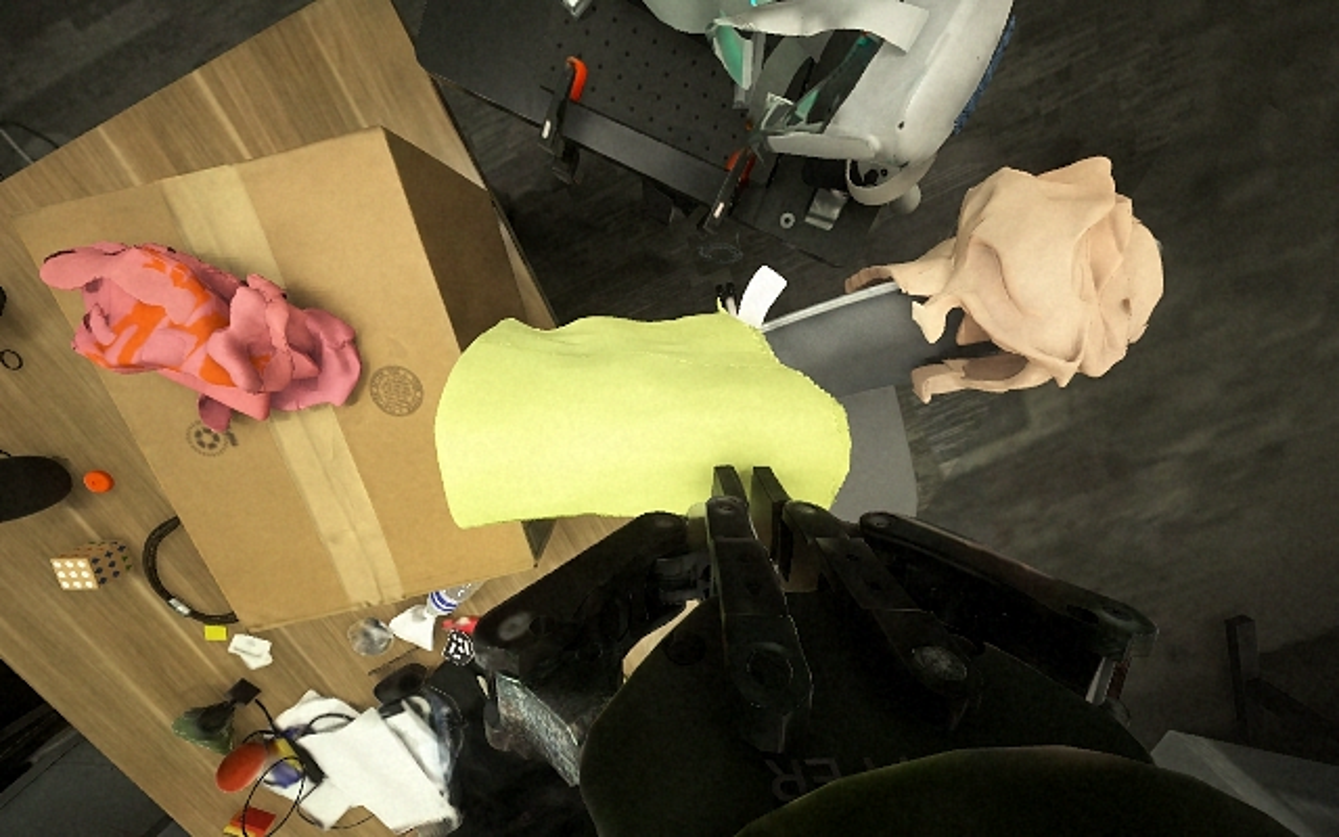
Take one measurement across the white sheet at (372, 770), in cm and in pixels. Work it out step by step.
Physical size ≈ 24.4 cm
Endpoints: (339, 730), (418, 825)
Size in the image = √((418 - 339)² + (825 - 730)²) = 124 px
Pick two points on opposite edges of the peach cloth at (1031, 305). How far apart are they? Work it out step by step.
Physical size ≈ 15.4 cm
Endpoints: (962, 204), (1076, 372)
Size in the image = √((1076 - 962)² + (372 - 204)²) = 203 px
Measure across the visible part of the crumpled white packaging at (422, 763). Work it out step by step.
Physical size ≈ 28.3 cm
Endpoints: (392, 699), (454, 830)
Size in the image = √((454 - 392)² + (830 - 699)²) = 145 px
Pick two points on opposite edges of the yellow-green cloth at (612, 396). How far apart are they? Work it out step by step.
Physical size ≈ 14.5 cm
Endpoints: (439, 406), (817, 386)
Size in the image = √((817 - 439)² + (406 - 386)²) = 379 px
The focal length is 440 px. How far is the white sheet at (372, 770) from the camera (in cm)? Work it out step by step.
Depth = focal length × physical size / size in the image = 440 × 24.4 / 124 = 86.6 cm
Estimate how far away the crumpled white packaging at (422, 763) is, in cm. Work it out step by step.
Depth = focal length × physical size / size in the image = 440 × 28.3 / 145 = 85.9 cm
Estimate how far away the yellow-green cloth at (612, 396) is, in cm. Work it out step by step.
Depth = focal length × physical size / size in the image = 440 × 14.5 / 379 = 16.8 cm
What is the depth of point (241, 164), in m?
0.388
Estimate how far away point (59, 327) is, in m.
0.665
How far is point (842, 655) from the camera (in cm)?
7.8
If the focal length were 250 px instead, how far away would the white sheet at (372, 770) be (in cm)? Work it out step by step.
Depth = focal length × physical size / size in the image = 250 × 24.4 / 124 = 49.2 cm
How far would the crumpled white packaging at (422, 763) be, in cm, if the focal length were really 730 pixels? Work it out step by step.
Depth = focal length × physical size / size in the image = 730 × 28.3 / 145 = 142.5 cm
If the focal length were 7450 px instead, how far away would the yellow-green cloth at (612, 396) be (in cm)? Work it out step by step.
Depth = focal length × physical size / size in the image = 7450 × 14.5 / 379 = 285.0 cm
